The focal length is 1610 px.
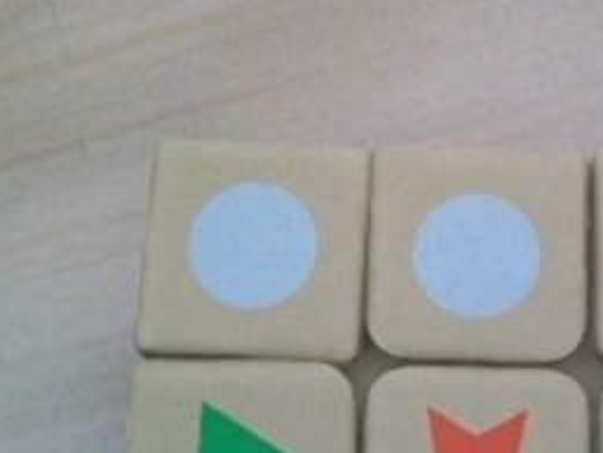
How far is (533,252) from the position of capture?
133mm

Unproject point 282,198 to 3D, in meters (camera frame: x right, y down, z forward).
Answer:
(-0.002, -0.002, 0.135)

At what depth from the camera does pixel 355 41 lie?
7.86 inches

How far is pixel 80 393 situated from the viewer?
7.58 inches

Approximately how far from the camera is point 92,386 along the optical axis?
0.632ft

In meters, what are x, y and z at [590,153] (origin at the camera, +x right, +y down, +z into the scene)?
(0.035, -0.009, 0.194)

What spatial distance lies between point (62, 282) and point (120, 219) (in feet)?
0.033

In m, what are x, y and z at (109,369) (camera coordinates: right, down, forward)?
(-0.022, 0.017, 0.193)

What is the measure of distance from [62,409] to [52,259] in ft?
0.059

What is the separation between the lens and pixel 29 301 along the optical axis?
0.642 ft

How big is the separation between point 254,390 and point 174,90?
0.250 feet

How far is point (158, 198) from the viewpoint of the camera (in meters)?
0.136

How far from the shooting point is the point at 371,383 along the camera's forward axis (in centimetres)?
13.4

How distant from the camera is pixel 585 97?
196 mm

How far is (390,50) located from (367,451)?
0.263ft

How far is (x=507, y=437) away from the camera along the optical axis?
0.129 m
